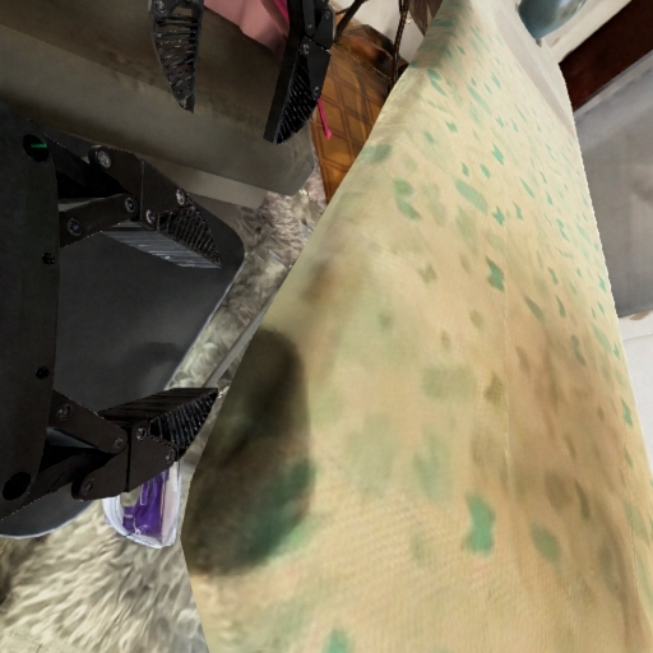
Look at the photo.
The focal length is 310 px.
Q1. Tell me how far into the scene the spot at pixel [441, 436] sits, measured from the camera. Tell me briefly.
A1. Looks like 9.7 centimetres.

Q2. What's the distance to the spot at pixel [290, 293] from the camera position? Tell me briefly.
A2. About 9.1 centimetres.

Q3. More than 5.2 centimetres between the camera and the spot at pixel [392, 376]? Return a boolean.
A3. true

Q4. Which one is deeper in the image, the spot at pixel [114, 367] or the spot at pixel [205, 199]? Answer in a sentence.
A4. That's the spot at pixel [205, 199].

